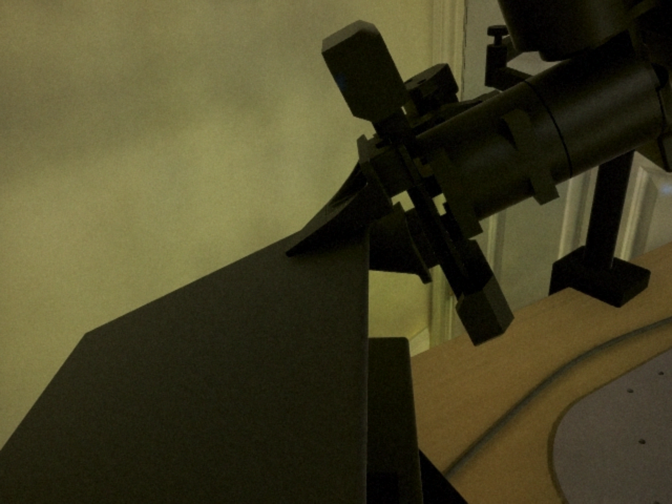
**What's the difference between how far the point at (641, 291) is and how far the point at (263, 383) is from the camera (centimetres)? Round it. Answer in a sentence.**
The point at (641, 291) is farther from the camera than the point at (263, 383) by 36 cm.

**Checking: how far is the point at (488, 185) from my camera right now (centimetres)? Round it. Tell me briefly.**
The point at (488, 185) is at a depth of 28 cm.

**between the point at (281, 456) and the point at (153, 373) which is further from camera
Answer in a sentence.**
Between the point at (153, 373) and the point at (281, 456), the one that lies farther from the camera is the point at (153, 373).

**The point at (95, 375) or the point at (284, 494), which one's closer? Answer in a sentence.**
The point at (284, 494) and the point at (95, 375) differ in depth, and the closer of them is the point at (284, 494).

